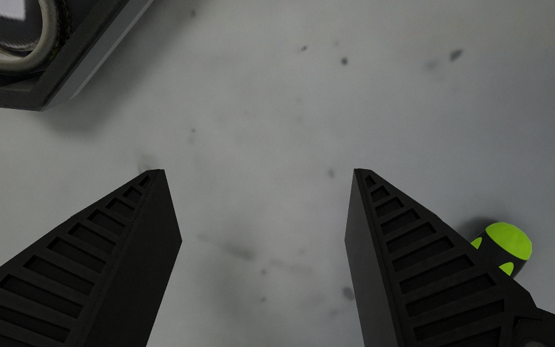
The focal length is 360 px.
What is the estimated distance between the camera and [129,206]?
84 millimetres

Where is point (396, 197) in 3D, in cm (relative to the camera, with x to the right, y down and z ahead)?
(2.8, 0.6, 8.4)

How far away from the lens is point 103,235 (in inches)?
3.02

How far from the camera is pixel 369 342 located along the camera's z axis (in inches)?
3.08

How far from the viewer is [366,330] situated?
0.081m

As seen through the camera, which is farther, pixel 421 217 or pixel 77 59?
pixel 77 59

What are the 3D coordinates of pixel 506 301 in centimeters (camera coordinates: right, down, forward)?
(4.0, 2.2, 6.3)

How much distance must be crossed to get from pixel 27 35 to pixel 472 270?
18.6cm

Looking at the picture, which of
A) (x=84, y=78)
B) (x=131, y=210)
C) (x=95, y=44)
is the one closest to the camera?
(x=131, y=210)

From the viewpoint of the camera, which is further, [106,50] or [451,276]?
[106,50]

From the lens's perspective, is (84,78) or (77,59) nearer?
(77,59)

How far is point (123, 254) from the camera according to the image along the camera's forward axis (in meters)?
0.073

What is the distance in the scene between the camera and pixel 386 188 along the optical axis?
0.086 meters

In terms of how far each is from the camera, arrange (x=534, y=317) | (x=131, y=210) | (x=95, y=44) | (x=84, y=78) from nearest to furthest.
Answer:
(x=534, y=317), (x=131, y=210), (x=95, y=44), (x=84, y=78)

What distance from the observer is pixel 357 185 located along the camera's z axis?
0.291 feet

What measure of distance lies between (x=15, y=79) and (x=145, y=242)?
14.3 centimetres

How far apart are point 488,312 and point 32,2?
0.623 feet

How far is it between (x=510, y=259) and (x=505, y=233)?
1.3 cm

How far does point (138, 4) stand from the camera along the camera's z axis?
0.154 m

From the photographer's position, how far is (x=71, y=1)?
0.501 ft

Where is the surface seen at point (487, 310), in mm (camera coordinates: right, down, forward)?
(36, 24, 63)

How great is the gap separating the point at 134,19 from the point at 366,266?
0.495 feet
